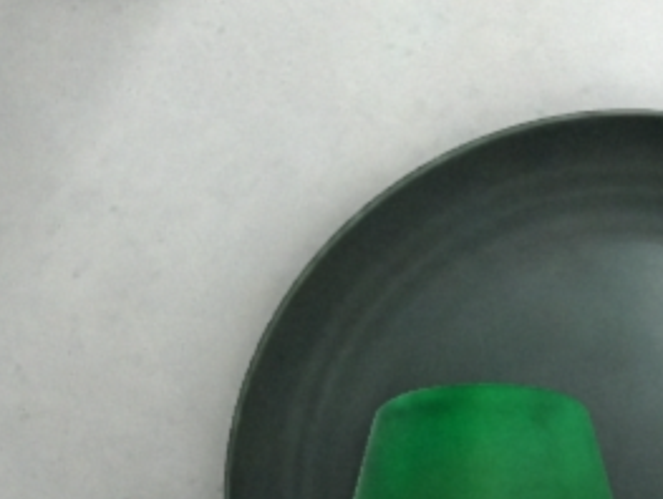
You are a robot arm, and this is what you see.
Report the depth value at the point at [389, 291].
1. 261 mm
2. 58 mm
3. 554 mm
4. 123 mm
1.
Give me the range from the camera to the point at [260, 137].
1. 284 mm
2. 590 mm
1.
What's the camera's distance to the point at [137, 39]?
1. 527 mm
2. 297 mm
2.
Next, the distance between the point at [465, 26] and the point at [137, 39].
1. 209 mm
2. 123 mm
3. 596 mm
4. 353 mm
2.
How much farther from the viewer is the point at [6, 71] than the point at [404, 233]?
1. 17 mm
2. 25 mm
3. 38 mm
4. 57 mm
4.
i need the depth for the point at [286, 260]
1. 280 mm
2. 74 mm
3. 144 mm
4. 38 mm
1.
